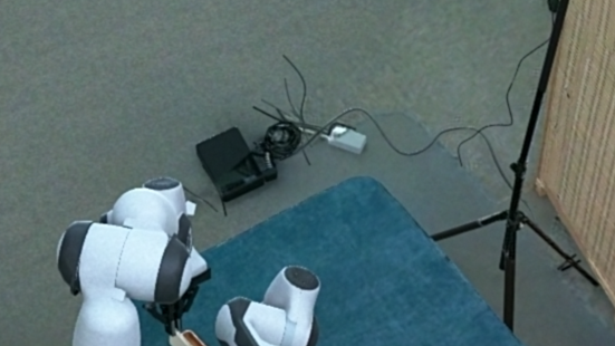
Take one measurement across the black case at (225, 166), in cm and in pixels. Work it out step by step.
Actual size: about 13.9 cm
Endpoints: (209, 176), (251, 153)
Size in the image = sqrt((251 - 209)^2 + (176 - 153)^2) = 48 px
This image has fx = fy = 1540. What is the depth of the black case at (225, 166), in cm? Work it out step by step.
Distance = focal length * actual size / size in the image = 1540 * 13.9 / 48 = 446.0 cm
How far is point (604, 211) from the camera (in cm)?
384.7
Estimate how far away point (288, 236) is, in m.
3.29
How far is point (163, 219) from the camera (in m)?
2.52
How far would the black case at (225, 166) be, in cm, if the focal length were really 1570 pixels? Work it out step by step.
Distance = focal length * actual size / size in the image = 1570 * 13.9 / 48 = 454.6 cm
